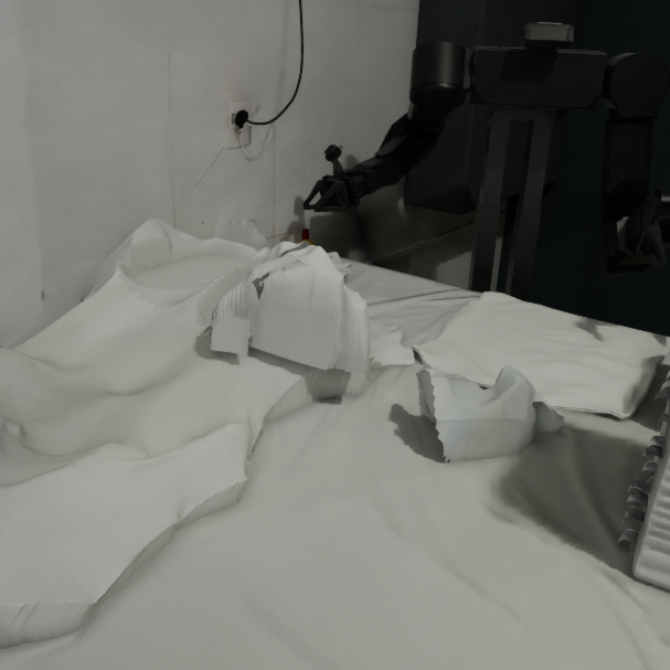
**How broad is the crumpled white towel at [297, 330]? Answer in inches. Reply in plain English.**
I'd estimate 7.8 inches.

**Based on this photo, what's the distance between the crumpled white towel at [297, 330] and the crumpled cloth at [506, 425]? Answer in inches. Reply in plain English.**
Roughly 12.1 inches.

